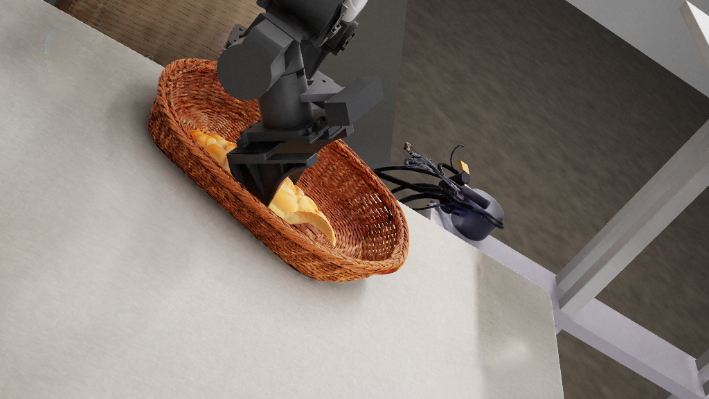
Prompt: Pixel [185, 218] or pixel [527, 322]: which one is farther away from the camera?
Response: Between pixel [527, 322] and pixel [185, 218], the one that lies farther from the camera is pixel [527, 322].

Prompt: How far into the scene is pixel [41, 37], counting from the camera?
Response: Judging by eye, pixel [41, 37] is 46.3 in from the camera.

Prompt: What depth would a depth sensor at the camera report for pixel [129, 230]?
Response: Pixel [129, 230] lies at roughly 40.0 in from the camera.

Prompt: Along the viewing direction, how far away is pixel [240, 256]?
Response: The camera is separated from pixel [240, 256] by 42.9 in.

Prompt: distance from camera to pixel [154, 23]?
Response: The estimated depth of pixel [154, 23] from the camera is 69.0 in.

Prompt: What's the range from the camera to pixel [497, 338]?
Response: Pixel [497, 338] lies at roughly 49.7 in from the camera.

